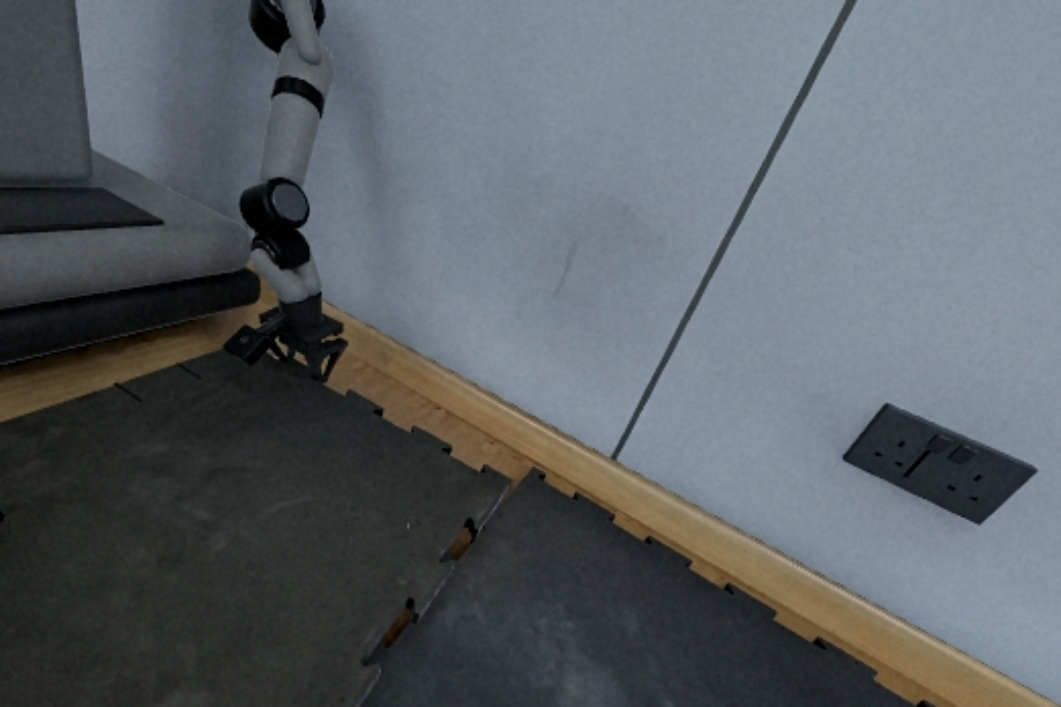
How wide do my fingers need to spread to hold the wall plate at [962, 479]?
9.0 cm

